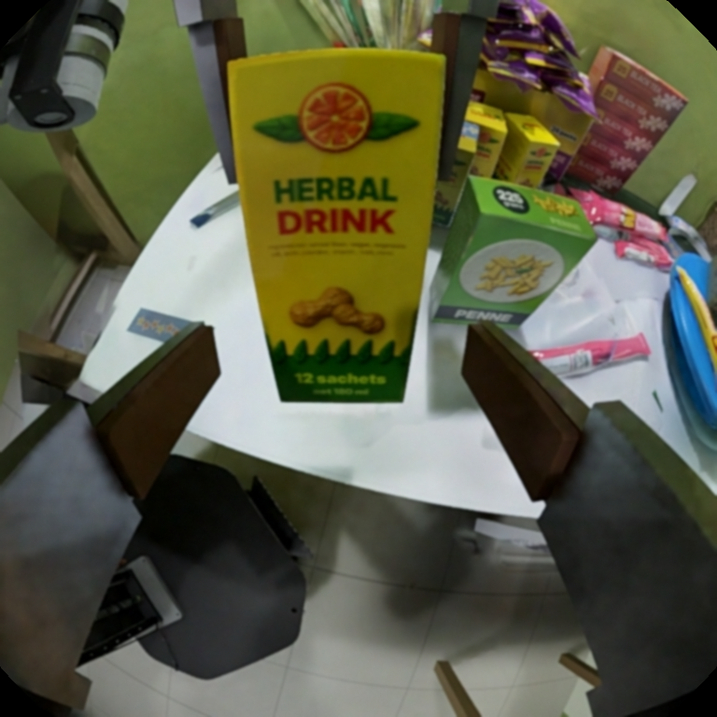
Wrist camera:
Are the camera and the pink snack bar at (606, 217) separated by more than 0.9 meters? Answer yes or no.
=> no
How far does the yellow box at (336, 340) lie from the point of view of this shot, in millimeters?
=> 105 millimeters
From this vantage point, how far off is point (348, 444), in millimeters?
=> 265 millimeters
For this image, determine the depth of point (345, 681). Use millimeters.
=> 680 millimeters
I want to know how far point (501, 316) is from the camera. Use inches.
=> 11 inches
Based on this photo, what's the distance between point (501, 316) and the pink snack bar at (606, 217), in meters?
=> 0.28 meters
